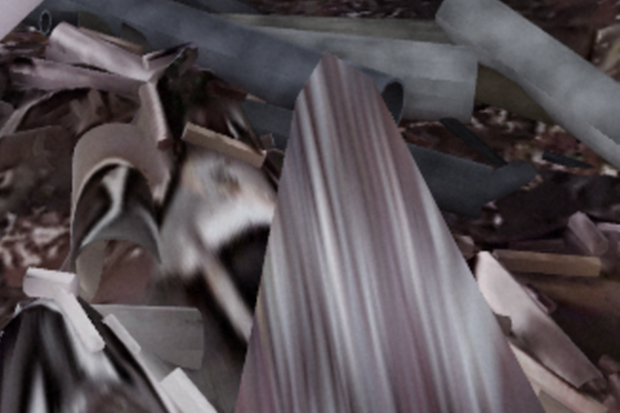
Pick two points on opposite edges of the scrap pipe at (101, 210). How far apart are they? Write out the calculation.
True span ≈ 4.3 cm
Endpoints: (72, 214), (153, 204)
Span in pixels = √((153 − 72)² + (214 − 204)²) = 82 px
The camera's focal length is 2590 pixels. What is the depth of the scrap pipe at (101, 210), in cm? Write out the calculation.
Depth = focal length × true span ÷ span in pixels = 2590 × 4.3 ÷ 82 = 135.8 cm
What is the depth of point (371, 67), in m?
1.612
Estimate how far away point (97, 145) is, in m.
1.387
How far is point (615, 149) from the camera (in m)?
1.554
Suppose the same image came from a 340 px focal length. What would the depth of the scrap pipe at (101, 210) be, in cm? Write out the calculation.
Depth = focal length × true span ÷ span in pixels = 340 × 4.3 ÷ 82 = 17.8 cm
